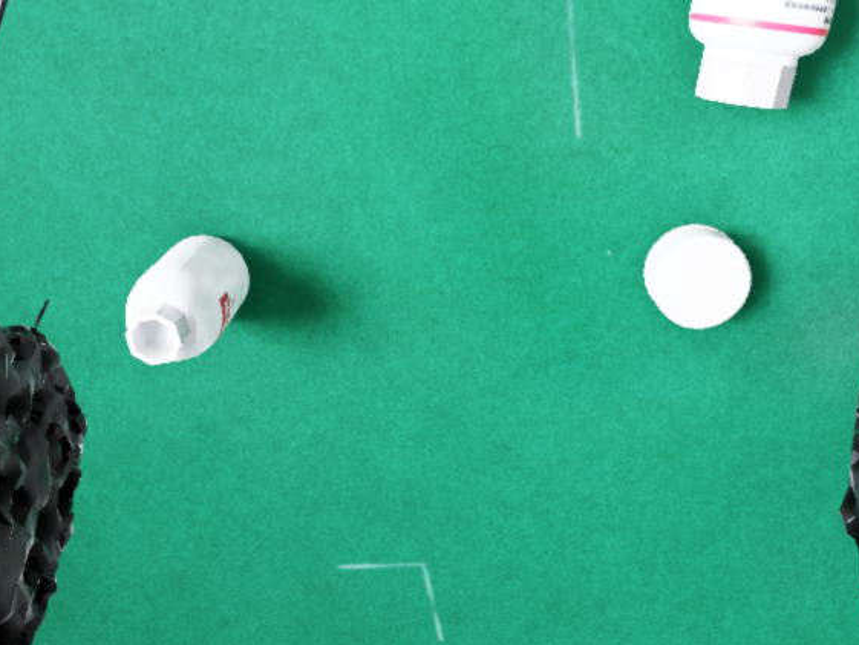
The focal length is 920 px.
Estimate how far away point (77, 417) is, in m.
0.083
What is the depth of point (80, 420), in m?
0.083
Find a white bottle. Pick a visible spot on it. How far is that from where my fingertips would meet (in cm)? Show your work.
Where the fingertips would meet: pixel (458, 386), depth: about 8.2 cm
White bottle: pixel (166, 325), depth: about 24.7 cm
Ahead = object depth - fingertip depth = 24.7 - 8.2 = 16.5 cm
Right of the fingertips: about -7.4 cm
Down from the fingertips: about -0.6 cm
Total distance = sqrt(ahead^2 + right^2 + down^2) = sqrt(16.5^2 + (-7.4)^2 + (-0.6)^2) = 18.1 cm
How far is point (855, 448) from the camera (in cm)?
8.1
